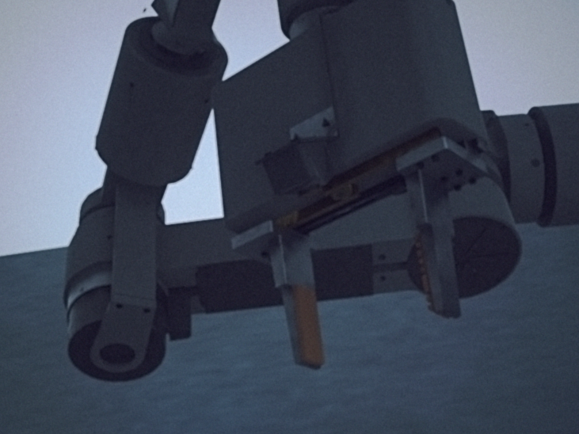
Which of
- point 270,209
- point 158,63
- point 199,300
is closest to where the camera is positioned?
point 270,209

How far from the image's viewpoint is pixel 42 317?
93.01 inches

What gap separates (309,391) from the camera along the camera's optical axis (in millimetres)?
2140

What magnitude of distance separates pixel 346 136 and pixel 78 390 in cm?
179.0

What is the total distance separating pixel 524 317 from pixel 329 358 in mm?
447

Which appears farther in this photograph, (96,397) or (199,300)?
(96,397)

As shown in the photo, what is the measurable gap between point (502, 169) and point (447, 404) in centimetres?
139.4

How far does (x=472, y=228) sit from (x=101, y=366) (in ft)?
0.877

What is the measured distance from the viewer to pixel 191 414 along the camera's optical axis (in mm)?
2100

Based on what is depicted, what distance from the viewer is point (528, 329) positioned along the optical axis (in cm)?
226.6

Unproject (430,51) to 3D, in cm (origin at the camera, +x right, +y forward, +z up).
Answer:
(6.5, 47.7, 7.6)

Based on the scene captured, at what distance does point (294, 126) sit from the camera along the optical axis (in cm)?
51.4

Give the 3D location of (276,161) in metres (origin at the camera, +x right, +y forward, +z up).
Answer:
(-0.006, 0.471, 0.025)

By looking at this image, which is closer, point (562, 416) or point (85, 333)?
point (85, 333)

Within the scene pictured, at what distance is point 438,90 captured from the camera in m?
0.467

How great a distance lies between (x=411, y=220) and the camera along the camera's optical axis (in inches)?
28.40

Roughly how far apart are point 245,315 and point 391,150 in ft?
6.189

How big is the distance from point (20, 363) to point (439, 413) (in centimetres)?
90.0

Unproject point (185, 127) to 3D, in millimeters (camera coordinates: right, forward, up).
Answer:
(-69, 688, 60)

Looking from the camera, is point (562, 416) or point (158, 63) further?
point (562, 416)

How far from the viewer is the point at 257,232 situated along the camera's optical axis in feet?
1.689

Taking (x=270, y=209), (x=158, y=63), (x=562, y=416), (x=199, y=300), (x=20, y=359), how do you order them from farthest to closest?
(x=20, y=359) → (x=562, y=416) → (x=199, y=300) → (x=158, y=63) → (x=270, y=209)

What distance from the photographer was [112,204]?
0.756 meters
